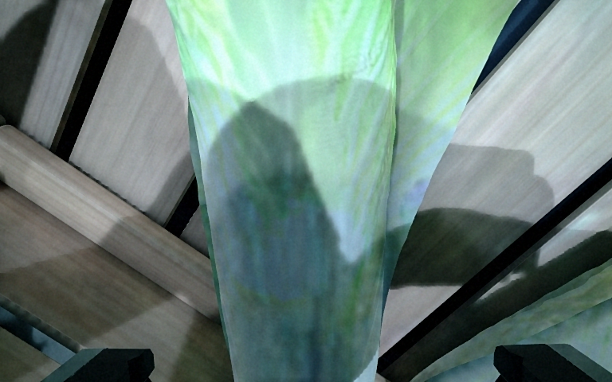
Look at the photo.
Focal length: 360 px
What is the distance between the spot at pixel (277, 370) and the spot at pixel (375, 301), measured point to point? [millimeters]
around 42 millimeters
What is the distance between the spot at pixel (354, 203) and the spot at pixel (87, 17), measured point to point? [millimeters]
around 157 millimeters
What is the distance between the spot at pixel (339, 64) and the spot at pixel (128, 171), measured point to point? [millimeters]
around 148 millimeters
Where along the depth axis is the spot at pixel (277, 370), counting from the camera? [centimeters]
around 12.4 centimeters
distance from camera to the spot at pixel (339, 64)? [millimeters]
around 94 millimeters
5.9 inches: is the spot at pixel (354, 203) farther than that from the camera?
no
